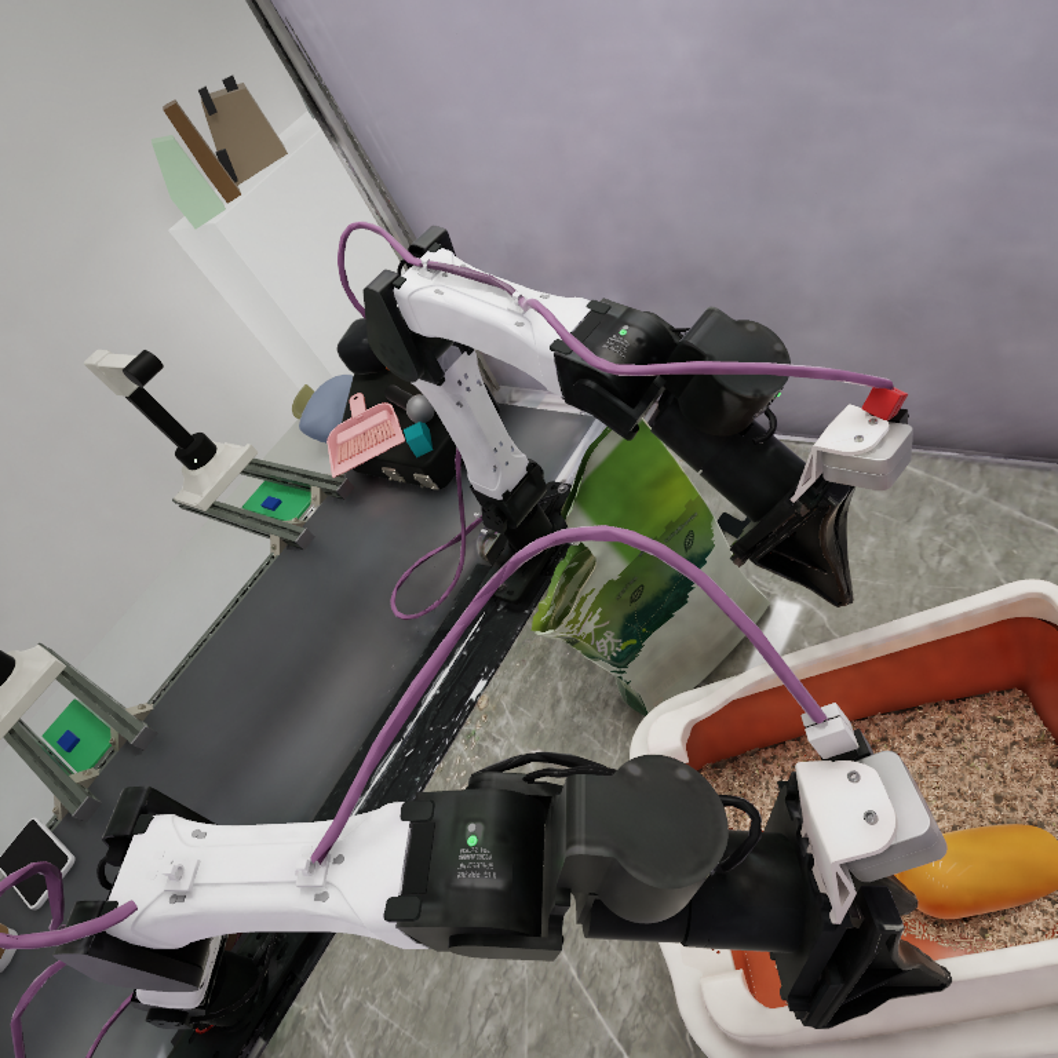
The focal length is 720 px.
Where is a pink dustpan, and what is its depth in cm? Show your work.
Position in the image: (360, 404)
Edges: (328, 444), (393, 411)
Span in pixels = sqrt((393 - 328)**2 + (444 - 411)**2) = 73 px
Actual span ~ 12.9 cm
Distance = focal length * actual span / span in pixels = 720 * 12.9 / 73 = 127.2 cm
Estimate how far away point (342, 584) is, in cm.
113.1
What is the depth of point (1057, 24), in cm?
51.1
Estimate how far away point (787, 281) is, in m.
0.808
